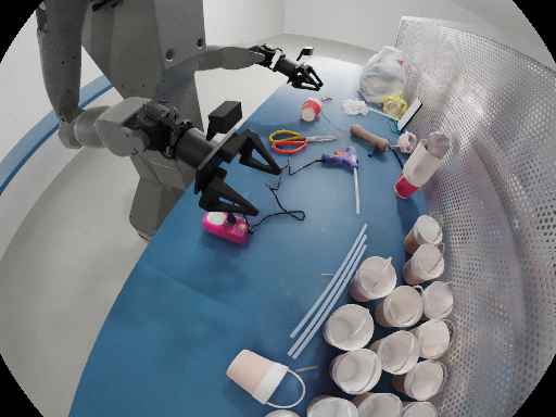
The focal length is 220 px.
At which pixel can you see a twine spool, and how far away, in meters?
[380,144], 0.616 meters

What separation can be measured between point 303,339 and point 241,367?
12.6 cm

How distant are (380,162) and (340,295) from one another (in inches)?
17.63

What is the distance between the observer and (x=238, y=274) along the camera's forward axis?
1.317 ft

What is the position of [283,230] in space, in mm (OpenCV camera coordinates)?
(13, 48, 464)

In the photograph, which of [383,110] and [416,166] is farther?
[383,110]

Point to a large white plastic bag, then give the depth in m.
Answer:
[383,75], 0.796 m

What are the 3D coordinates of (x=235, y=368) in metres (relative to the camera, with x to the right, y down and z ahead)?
(-0.063, 0.235, 0.253)

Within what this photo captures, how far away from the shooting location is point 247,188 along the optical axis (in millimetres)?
532

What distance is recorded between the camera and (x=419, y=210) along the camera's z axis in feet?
1.695

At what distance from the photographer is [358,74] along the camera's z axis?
1.191m

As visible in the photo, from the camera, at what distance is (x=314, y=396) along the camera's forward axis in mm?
266

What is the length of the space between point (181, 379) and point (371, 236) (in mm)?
492

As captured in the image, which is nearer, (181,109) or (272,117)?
(181,109)

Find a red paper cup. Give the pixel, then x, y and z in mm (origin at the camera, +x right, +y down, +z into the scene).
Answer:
(307,111), at (105, -342, 704)

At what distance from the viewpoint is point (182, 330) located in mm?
326

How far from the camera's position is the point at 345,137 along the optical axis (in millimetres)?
691

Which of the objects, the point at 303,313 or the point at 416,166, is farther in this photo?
the point at 416,166

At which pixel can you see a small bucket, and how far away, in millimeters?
[365,285], 389 millimeters

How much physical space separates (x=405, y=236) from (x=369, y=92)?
0.747 metres

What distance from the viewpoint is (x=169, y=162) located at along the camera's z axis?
63.7cm
